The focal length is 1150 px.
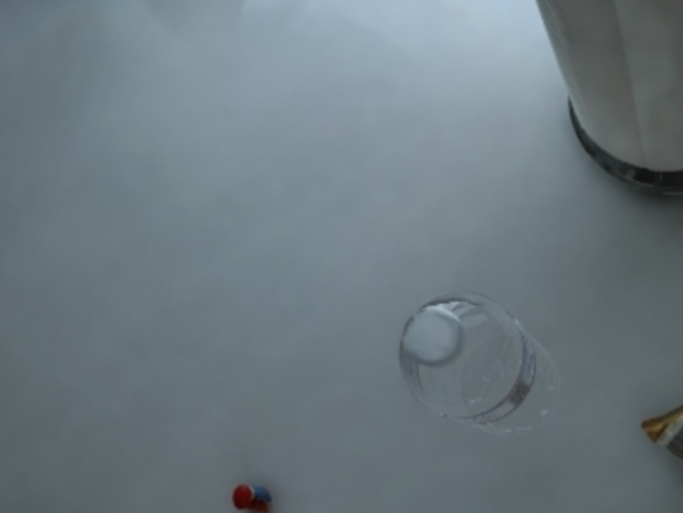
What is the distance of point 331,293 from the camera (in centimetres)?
76.0

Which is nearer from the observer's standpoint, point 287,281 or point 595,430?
point 595,430

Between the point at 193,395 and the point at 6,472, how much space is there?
0.147 metres

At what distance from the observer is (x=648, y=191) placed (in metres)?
0.710

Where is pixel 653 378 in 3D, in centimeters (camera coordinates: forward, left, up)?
(68.4, -18.7, -7.3)

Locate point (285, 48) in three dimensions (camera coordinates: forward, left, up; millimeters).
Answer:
(812, 39, 147)

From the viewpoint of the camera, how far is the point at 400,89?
30.59 inches

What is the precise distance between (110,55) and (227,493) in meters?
0.334

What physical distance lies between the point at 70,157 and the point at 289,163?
0.563ft

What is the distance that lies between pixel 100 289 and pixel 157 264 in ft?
0.149

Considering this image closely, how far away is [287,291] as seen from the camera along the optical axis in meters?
0.770

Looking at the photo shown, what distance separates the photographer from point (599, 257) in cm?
71.0

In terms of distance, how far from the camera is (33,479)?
79.8cm

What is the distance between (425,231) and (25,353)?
299 mm

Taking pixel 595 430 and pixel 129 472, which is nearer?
pixel 595 430

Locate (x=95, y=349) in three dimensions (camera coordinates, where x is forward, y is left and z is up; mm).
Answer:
(806, 170, -65)

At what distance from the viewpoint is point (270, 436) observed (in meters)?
0.752

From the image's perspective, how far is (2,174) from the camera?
2.828 ft

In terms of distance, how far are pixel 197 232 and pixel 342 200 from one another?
4.19 inches

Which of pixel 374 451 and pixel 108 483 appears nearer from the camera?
pixel 374 451

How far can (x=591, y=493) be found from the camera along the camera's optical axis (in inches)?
26.81
